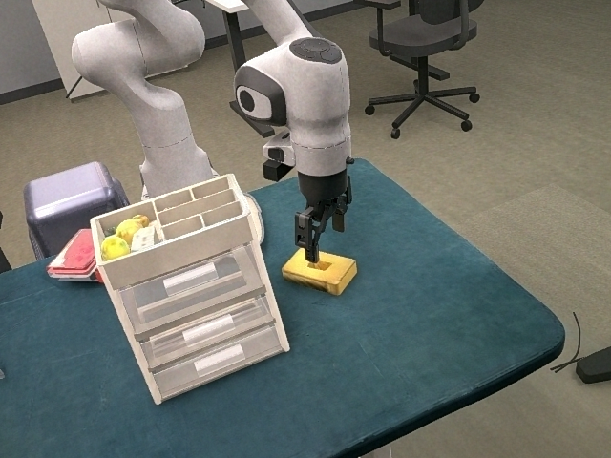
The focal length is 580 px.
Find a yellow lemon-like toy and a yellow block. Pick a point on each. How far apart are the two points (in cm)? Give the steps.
Yellow lemon-like toy: at (115, 250), depth ≈ 71.1 cm
Yellow block: at (327, 272), depth ≈ 98.5 cm
Gap across the image ≈ 27.5 cm
Depth gap = 98.5 − 71.1 = 27.4 cm
Straight-line distance = √(gap across the image² + depth gap²) = √(27.5² + 27.4²) = 38.8 cm
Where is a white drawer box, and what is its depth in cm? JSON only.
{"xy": [168, 294], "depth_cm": 73.7}
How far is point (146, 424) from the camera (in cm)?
80.4
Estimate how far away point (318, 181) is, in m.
0.850
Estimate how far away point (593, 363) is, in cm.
164.1
